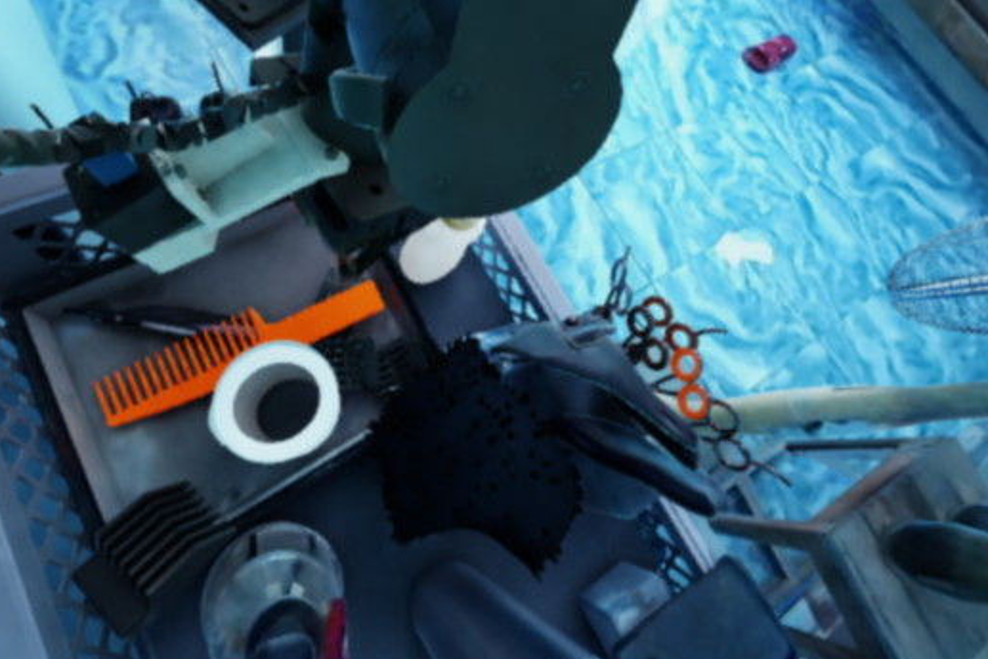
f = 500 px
The white paper roll located at (x=247, y=388): how wide, in millimetres? -> 70
